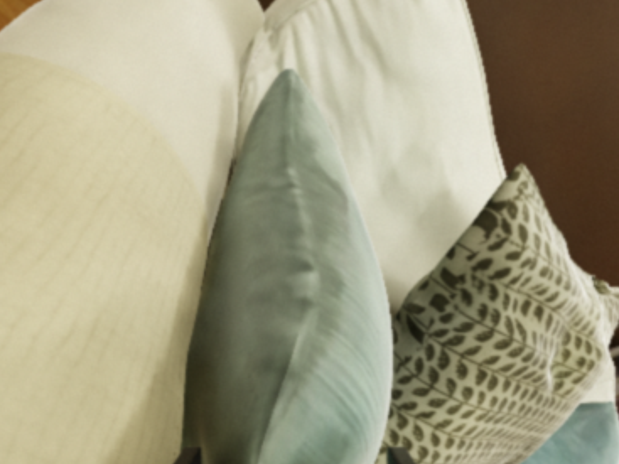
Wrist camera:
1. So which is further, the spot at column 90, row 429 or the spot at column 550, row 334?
The spot at column 550, row 334.
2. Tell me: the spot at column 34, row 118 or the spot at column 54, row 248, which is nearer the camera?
The spot at column 54, row 248.
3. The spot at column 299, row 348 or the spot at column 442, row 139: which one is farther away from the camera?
The spot at column 442, row 139.
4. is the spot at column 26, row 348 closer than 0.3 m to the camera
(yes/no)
Yes.
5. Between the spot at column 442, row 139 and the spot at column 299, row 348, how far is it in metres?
Around 0.405 m.
